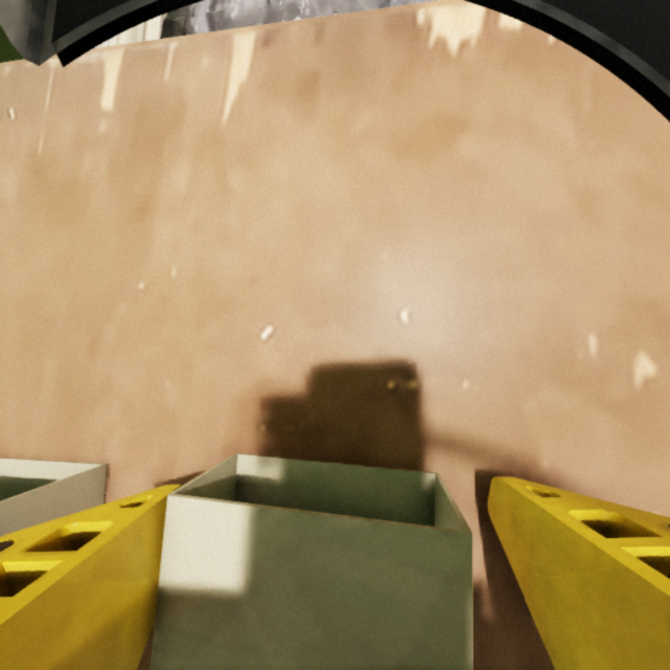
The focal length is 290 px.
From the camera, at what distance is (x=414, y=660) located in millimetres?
63

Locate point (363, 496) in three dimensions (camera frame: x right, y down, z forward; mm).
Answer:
(10, 58, 103)

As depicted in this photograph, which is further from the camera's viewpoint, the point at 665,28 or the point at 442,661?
the point at 442,661

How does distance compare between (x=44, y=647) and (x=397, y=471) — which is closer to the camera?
(x=44, y=647)

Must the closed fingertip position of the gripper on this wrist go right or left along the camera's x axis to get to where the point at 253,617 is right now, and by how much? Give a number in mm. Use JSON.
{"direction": "left", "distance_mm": 21}

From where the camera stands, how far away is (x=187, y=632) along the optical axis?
0.233 feet

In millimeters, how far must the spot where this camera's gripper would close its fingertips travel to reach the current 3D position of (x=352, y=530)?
22

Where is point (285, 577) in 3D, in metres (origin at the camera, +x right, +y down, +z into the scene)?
(-0.012, 0.058, 0.069)

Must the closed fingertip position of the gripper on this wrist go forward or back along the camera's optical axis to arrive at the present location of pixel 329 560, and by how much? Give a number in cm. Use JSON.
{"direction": "back", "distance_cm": 2.2}

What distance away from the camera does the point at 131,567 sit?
2.57 inches

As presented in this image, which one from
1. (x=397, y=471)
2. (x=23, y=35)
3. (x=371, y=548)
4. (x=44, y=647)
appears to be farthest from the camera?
(x=397, y=471)

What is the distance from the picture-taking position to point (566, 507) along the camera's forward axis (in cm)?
6.8

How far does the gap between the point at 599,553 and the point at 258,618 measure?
7.5cm

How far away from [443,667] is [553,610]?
0.028 m

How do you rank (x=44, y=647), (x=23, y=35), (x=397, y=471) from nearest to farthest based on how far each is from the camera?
(x=23, y=35) → (x=44, y=647) → (x=397, y=471)

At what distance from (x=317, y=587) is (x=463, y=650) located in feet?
0.109

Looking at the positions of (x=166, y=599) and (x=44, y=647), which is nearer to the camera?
(x=44, y=647)

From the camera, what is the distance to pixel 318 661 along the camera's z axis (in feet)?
0.216

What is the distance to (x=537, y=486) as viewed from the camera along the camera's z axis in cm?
7.9

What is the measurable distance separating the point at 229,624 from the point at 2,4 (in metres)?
0.102

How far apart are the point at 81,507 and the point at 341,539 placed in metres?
0.107

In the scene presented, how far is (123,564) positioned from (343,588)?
0.049 m

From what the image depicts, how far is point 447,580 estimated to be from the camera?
0.064 m

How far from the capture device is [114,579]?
61 millimetres

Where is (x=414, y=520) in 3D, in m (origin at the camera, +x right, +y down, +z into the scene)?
(0.027, 0.064, 0.100)

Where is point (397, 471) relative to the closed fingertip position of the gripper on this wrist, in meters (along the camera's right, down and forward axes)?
(0.021, -0.001, 0.013)

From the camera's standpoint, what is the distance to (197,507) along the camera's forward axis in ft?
0.243
